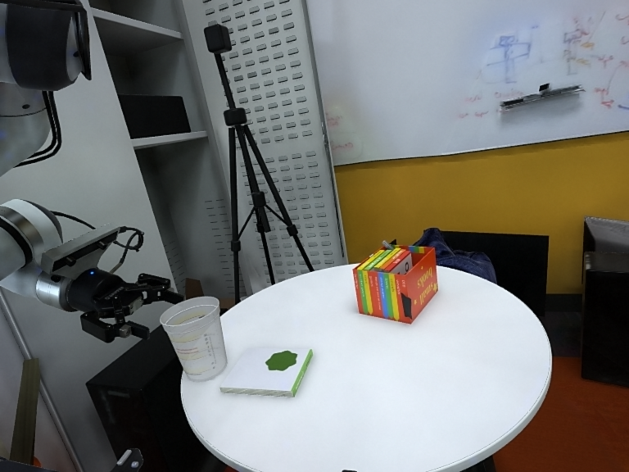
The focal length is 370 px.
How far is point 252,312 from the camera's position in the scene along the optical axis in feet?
2.568

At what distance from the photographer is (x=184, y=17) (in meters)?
1.676

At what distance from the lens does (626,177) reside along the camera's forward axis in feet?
5.162

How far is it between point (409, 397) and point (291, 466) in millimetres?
170

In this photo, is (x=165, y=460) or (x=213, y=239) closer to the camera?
(x=165, y=460)

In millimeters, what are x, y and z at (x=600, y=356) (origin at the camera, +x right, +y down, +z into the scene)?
(1042, 437, 1331)

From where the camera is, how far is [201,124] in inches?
73.81

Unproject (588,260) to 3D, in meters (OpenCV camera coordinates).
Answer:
(0.993, 0.091, 1.326)

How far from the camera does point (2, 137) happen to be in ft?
1.406

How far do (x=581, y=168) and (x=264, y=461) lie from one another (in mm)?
1809

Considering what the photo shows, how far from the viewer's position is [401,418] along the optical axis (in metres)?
0.446

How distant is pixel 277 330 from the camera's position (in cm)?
69.4

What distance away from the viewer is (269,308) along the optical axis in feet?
2.582

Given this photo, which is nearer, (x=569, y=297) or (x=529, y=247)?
(x=529, y=247)

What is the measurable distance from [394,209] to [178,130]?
1.143 meters

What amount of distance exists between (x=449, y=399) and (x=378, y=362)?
0.118 meters

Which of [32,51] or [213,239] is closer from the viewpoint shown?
[32,51]
